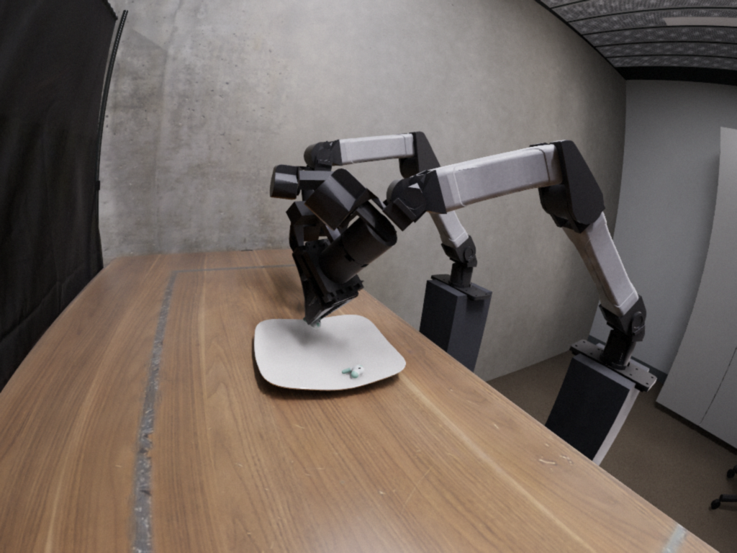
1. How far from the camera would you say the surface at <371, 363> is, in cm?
48.3
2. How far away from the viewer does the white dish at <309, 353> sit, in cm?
50.0
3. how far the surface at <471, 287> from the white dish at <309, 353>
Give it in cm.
58.2
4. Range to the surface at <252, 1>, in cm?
84.9
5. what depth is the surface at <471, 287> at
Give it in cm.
92.5
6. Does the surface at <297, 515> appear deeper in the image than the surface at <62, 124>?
No
